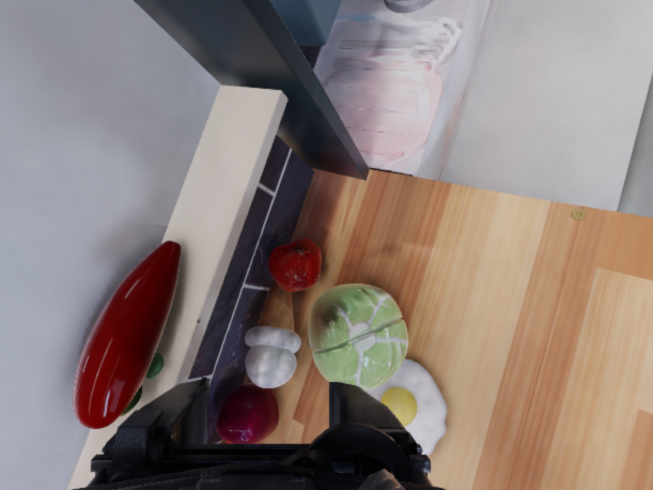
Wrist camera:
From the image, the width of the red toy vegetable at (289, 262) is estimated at 39mm.
